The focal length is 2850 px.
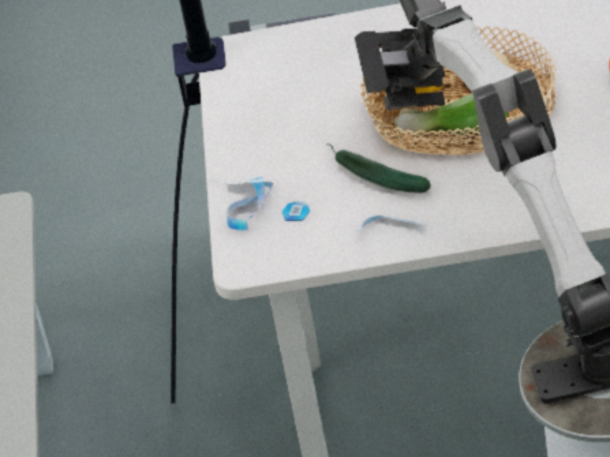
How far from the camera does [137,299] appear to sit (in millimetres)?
5364

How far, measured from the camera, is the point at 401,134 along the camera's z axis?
4412 mm

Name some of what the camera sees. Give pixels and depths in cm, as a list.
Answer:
- dark green cucumber [371,175]: 439.6 cm
- curled blue strip [242,225]: 437.0 cm

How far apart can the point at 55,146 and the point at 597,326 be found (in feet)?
6.351

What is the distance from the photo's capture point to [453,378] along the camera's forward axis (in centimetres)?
511.9

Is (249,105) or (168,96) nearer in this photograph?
(249,105)

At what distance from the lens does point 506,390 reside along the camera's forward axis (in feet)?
16.671

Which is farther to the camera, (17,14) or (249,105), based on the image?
(17,14)

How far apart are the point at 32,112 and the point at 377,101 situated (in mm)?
1417

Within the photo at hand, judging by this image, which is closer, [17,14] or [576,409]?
[576,409]

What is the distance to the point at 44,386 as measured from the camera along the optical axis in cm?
523.8

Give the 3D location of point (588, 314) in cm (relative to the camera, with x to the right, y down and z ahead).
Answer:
(39.8, 12.1, 400.1)

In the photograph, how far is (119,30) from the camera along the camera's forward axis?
592.1 centimetres

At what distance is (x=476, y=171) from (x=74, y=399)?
112.7 centimetres

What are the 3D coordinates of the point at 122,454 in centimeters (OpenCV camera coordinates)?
(-32.7, 40.5, 509.5)

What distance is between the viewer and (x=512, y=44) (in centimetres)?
460.3

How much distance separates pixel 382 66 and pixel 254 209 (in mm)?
306

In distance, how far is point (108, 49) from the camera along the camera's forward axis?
5882 millimetres
